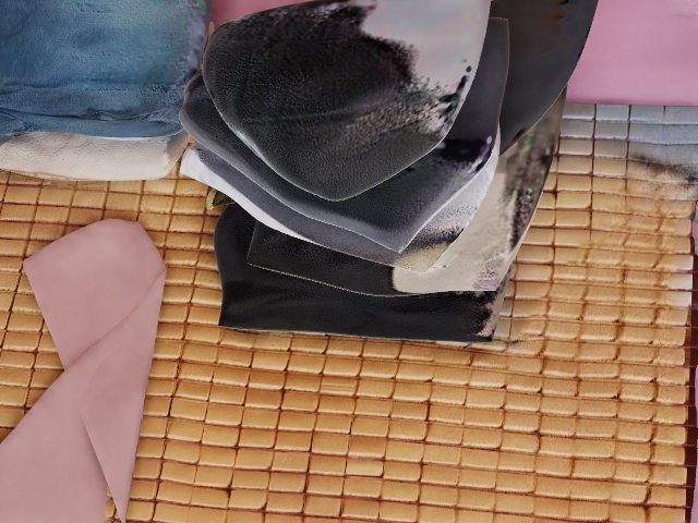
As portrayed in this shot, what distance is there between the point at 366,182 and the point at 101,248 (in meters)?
0.37

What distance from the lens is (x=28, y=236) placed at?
2044 mm

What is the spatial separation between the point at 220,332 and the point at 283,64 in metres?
0.31

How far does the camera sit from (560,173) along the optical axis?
2.05 meters

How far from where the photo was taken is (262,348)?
1.97 metres

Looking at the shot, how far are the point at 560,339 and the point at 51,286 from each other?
52.2 cm

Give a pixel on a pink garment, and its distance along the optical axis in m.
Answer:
[64,477], 1.891 m

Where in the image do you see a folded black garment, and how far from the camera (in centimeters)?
(338, 108), 179.4 centimeters

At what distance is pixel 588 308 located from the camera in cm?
196.8

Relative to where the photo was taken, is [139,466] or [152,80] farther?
[152,80]

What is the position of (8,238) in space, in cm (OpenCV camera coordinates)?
(-35.8, -2.5, 204.5)

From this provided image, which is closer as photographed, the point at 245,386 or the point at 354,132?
the point at 354,132

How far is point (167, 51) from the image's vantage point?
2048 mm

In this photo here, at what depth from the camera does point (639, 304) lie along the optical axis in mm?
1967

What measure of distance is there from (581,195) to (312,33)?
37.0 centimetres

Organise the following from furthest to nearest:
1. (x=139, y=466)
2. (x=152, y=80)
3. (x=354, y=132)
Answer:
(x=152, y=80)
(x=139, y=466)
(x=354, y=132)

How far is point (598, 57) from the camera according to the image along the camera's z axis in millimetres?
2108

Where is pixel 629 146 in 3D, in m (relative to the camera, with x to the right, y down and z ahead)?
(0.296, -0.121, 2.054)

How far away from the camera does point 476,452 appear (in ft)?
6.21
